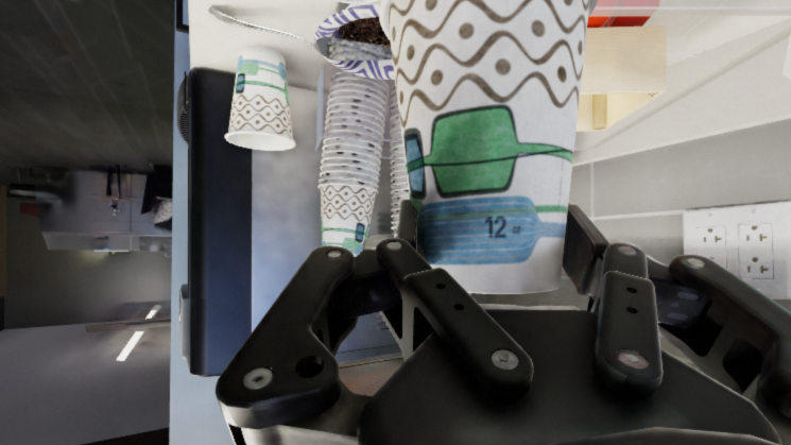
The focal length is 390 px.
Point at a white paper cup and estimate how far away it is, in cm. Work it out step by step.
Location: (252, 127)
Edges: (259, 149), (275, 51)
Apparent size = √((275 - 259)² + (149 - 51)²) = 99 px
Real size ≈ 13.4 cm
Distance from the camera = focal length × real size / apparent size = 390 × 13.4 / 99 = 52.8 cm
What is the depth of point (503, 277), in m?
0.136
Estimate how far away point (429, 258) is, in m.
0.150
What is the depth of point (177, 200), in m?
0.936
